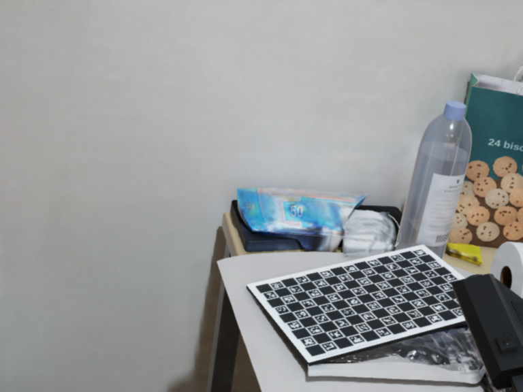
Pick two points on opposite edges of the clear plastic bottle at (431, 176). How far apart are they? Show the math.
Actual size ≈ 7.7 cm
Opposite edges: (412, 172), (462, 184)
Size in the image = √((462 - 412)² + (184 - 172)²) = 51 px
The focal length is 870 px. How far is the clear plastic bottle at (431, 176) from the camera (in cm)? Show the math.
Depth = focal length × actual size / size in the image = 870 × 7.7 / 51 = 131.4 cm
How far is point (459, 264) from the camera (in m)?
1.413
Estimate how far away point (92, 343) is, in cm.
156.9
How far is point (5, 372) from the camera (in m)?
1.562
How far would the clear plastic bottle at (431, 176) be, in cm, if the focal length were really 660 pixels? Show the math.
Depth = focal length × actual size / size in the image = 660 × 7.7 / 51 = 99.6 cm
